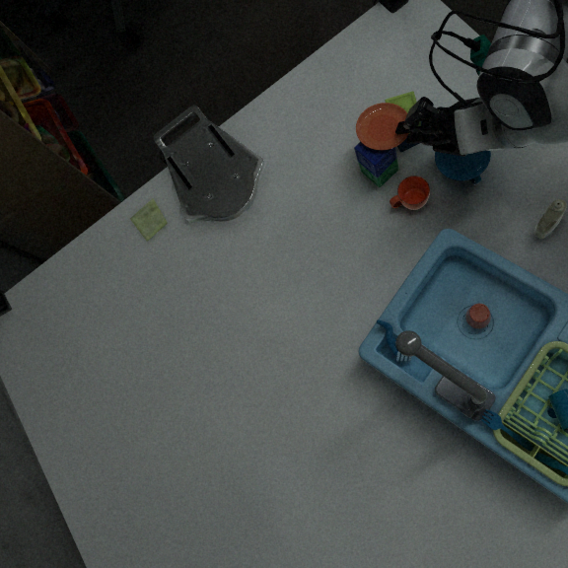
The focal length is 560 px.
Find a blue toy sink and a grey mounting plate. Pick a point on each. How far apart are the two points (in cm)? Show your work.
Blue toy sink: pixel (546, 310), depth: about 91.5 cm
Grey mounting plate: pixel (208, 179), depth: about 115.9 cm
Difference in the image plane: about 65.0 cm
Depth difference = 115.9 - 91.5 = 24.4 cm
Straight-line distance = sqrt(difference in the image plane^2 + depth difference^2) = sqrt(65.0^2 + 24.4^2) = 69.4 cm
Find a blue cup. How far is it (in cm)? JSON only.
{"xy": [567, 408], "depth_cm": 83.8}
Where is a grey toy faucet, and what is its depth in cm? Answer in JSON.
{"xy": [480, 397], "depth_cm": 72.1}
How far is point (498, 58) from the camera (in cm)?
68.0
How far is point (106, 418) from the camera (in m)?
1.093
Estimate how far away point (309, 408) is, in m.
1.008
